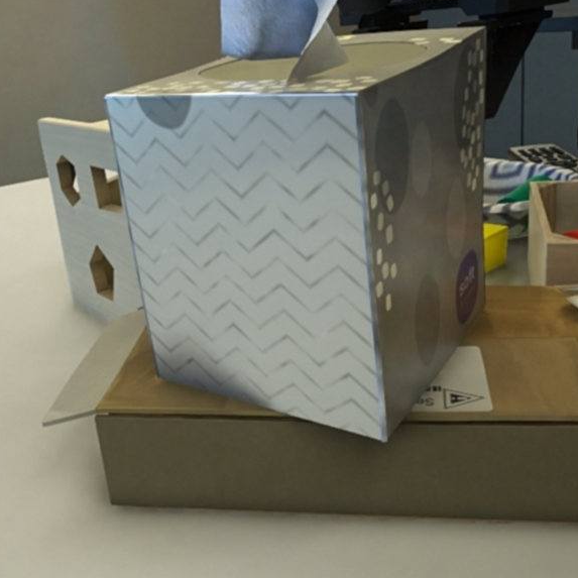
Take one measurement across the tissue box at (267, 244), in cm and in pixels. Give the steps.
Physical size ≈ 15.1 cm
Edge pixels: (133, 253), (483, 230)
Apparent size = √((483 - 133)² + (253 - 230)²) = 351 px
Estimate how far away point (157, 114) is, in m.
0.270
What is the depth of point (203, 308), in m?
0.295
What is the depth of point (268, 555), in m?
0.288
